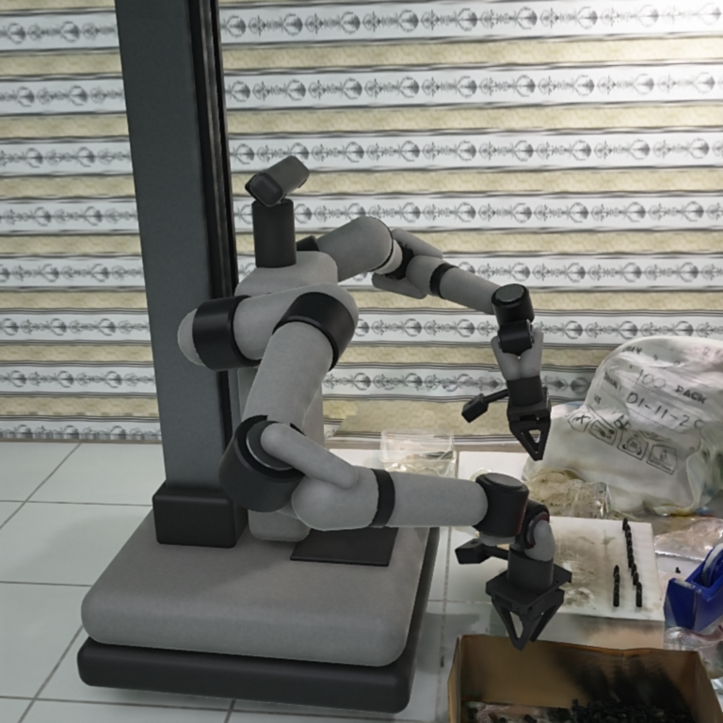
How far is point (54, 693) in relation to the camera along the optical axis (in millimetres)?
1482

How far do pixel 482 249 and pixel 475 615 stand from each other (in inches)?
33.44

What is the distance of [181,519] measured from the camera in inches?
58.10

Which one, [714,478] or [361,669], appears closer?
[361,669]

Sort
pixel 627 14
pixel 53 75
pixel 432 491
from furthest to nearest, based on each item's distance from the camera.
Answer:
pixel 53 75
pixel 627 14
pixel 432 491

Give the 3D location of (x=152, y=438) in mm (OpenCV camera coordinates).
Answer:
(-511, 188, 2371)

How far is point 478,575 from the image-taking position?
175.5 centimetres

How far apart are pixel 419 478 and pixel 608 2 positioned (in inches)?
51.20

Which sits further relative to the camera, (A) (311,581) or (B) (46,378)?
(B) (46,378)

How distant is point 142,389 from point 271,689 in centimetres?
114.2

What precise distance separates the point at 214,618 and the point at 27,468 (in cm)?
107.1

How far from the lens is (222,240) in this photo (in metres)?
1.390

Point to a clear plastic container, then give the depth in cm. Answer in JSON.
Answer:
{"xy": [401, 445], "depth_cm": 220.5}

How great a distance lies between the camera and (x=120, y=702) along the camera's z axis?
1.456 metres

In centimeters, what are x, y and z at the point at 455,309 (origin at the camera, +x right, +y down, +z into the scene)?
(21.3, -11.9, 219.7)

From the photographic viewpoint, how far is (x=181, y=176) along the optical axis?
1.322 metres

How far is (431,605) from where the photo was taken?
5.479ft

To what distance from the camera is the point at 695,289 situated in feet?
6.975
